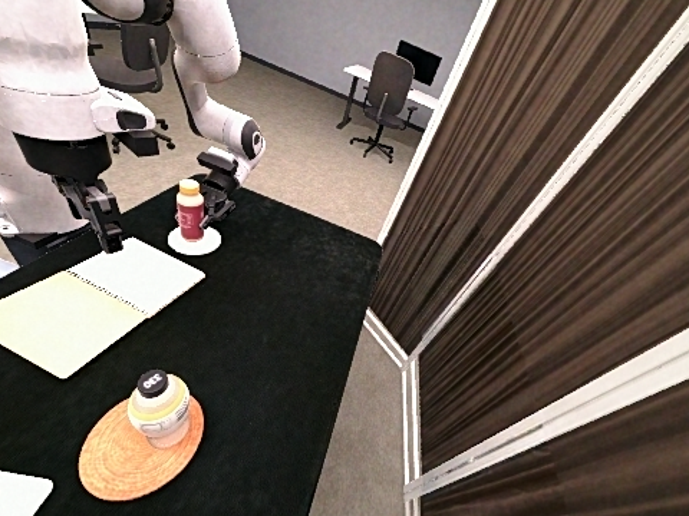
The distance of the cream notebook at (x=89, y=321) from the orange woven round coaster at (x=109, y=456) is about 10 inches.
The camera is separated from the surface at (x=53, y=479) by 17 inches.
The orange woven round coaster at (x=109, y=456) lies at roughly 18 inches from the camera.
